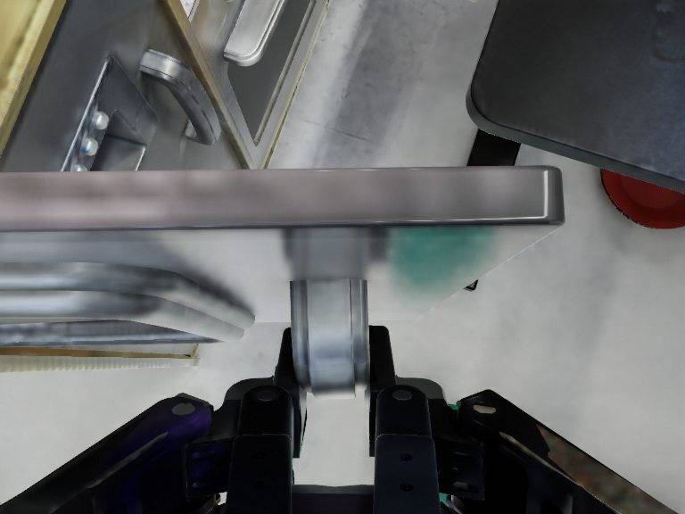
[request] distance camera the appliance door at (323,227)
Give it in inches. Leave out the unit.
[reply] 4.2
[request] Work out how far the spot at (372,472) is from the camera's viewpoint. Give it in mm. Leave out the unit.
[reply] 1065
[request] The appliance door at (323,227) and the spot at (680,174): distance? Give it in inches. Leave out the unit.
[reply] 13.9
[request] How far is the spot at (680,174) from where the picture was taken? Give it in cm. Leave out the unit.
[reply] 40.3
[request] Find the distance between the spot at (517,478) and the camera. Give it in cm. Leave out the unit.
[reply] 15.7
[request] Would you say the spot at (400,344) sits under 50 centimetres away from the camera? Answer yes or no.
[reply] No
